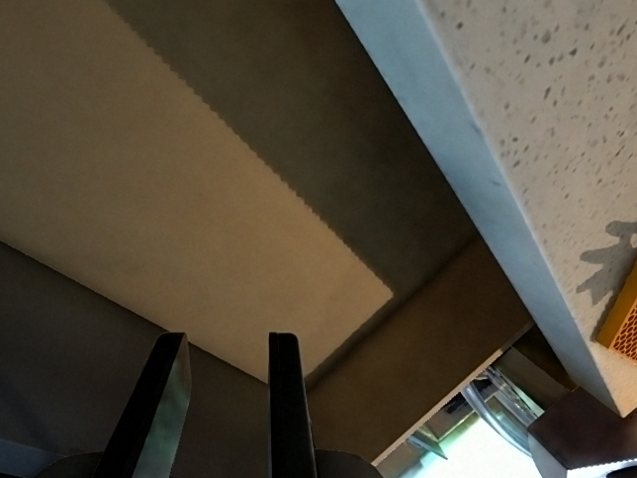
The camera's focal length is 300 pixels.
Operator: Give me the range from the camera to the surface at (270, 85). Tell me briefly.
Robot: 9.6 in from the camera.
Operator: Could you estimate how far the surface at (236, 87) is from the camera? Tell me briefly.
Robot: Roughly 9.2 in.
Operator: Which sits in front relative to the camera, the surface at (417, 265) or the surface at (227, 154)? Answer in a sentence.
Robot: The nearer one is the surface at (227, 154).
